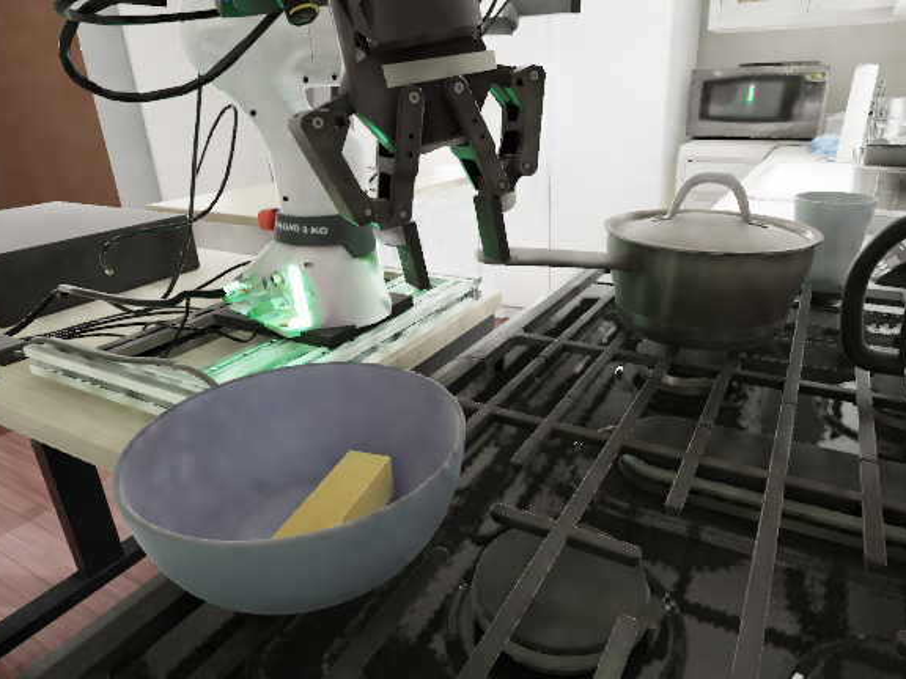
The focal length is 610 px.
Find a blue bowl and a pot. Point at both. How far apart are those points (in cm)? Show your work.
Blue bowl: pixel (197, 451), depth ≈ 35.4 cm
Pot: pixel (669, 315), depth ≈ 54.4 cm
Offset in the image plane ≈ 34.2 cm
Depth offset = 54.4 - 35.4 = 19.0 cm
Total distance = √(offset in the image plane² + depth offset²) = √(34.2² + 19.0²) = 39.1 cm
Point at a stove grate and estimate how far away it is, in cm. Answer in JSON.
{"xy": [538, 311], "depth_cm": 66.5}
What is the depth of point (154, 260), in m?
1.112
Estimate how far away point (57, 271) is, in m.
0.971
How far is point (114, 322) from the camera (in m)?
0.940
